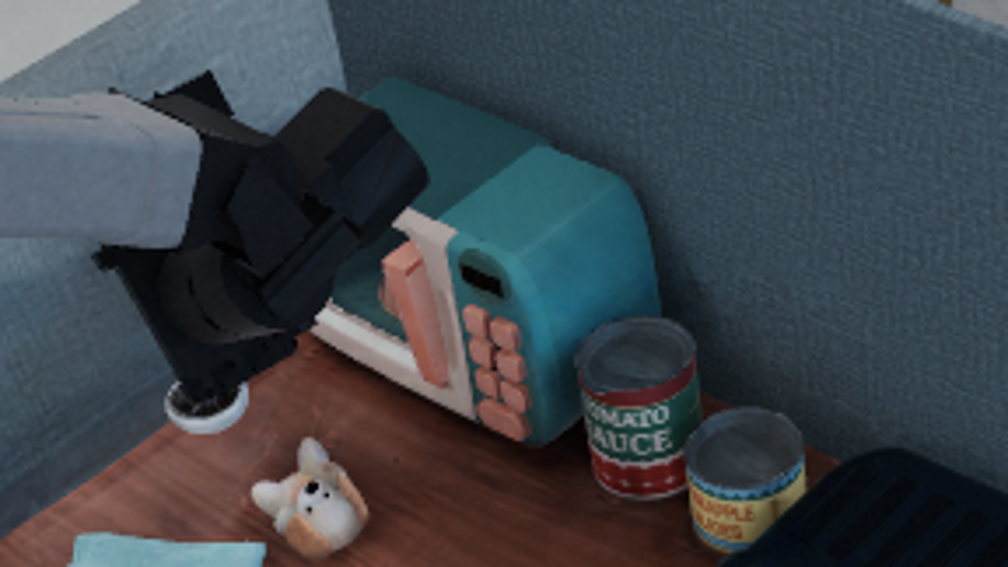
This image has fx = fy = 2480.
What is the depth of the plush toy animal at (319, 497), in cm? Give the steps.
Physical size ~ 4.9 cm
Endpoints: (280, 531), (346, 475)
Size in pixels = sqrt((346 - 280)**2 + (531 - 475)**2) = 87 px
Distance = focal length * physical size / size in pixels = 2480 * 4.9 / 87 = 139.7 cm
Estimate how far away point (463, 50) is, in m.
1.434
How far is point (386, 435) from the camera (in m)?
1.458
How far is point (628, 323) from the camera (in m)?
1.391
